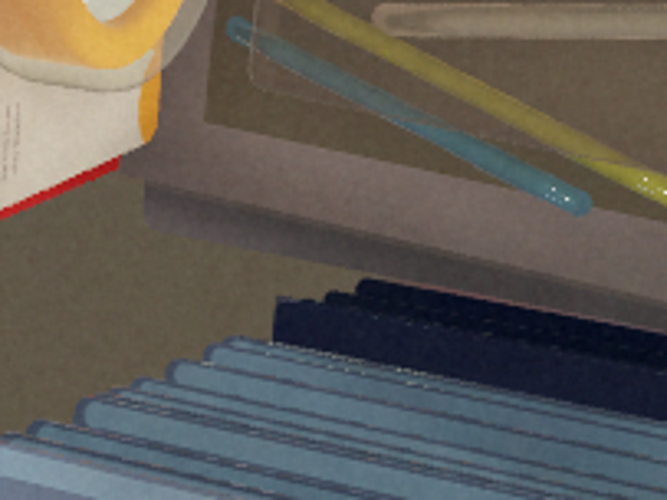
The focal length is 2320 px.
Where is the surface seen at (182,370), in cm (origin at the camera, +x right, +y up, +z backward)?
(-2.6, -2.1, -40.0)

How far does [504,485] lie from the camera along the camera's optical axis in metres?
0.334

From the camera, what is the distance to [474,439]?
0.384m

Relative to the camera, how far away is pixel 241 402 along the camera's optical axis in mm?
374

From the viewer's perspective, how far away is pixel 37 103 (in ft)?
1.227

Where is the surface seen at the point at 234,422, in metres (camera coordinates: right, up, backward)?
(-0.015, -0.026, -0.346)

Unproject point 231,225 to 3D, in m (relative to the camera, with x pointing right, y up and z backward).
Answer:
(-0.019, 0.005, -0.438)

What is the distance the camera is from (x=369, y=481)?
33.0 cm

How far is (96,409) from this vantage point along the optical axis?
344 millimetres

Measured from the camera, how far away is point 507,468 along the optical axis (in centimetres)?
36.1

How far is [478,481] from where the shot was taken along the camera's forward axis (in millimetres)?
335

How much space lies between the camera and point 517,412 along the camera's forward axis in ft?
1.345
